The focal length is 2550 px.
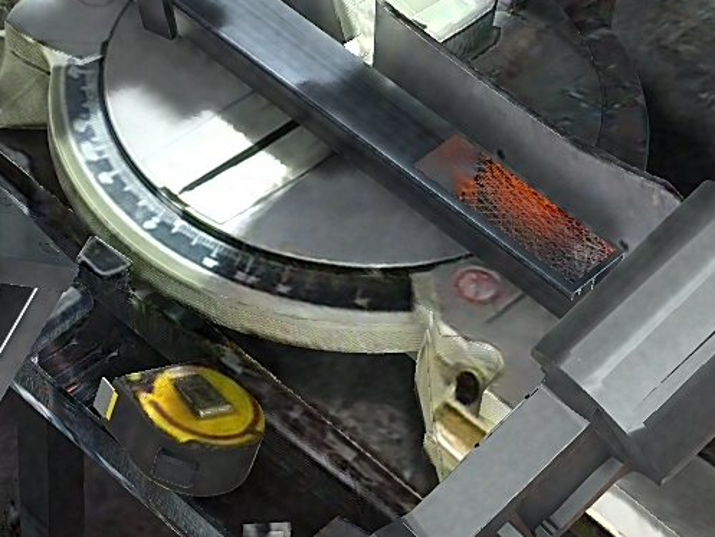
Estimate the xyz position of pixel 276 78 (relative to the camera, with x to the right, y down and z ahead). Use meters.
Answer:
(-0.044, -0.103, 1.387)

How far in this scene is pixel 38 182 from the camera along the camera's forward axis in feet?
4.865

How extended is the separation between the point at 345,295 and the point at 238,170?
0.329ft

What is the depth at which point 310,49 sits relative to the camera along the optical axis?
1.399 m

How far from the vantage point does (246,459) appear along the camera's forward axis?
1349mm

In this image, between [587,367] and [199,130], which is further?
[199,130]

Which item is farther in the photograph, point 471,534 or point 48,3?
point 48,3

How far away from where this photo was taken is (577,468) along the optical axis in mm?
948

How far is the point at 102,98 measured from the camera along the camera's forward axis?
1426 mm

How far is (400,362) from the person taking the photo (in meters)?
1.414

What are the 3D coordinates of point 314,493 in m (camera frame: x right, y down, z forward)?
(-0.023, 0.122, 1.383)

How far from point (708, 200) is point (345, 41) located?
0.527 m

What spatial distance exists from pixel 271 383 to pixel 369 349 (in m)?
0.058

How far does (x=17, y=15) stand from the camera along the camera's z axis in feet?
4.808

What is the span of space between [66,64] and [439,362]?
285 millimetres

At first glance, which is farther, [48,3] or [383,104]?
[48,3]

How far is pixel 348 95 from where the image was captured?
4.521 feet
